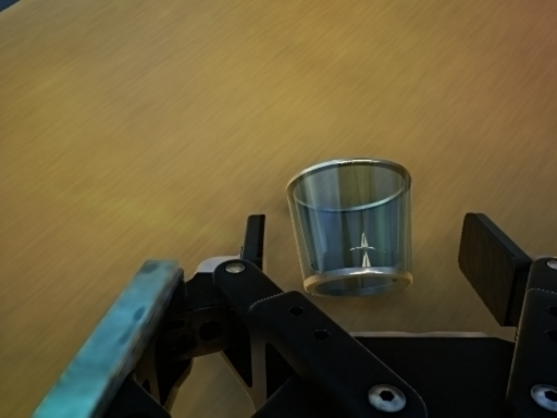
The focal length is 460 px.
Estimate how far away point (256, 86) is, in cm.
24.4
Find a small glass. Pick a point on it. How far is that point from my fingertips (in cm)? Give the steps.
Where the fingertips would meet: at (361, 229), depth: about 17.2 cm
Small glass: at (369, 250), depth: about 15.2 cm
Ahead = object depth - fingertip depth = 15.2 - 17.2 = -2.0 cm
Right of the fingertips: about -0.1 cm
Down from the fingertips: about 0.6 cm
Total distance = sqrt(ahead^2 + right^2 + down^2) = sqrt((-2.0)^2 + (-0.1)^2 + 0.6^2) = 2.1 cm
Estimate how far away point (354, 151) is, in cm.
22.2
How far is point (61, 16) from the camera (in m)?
0.273
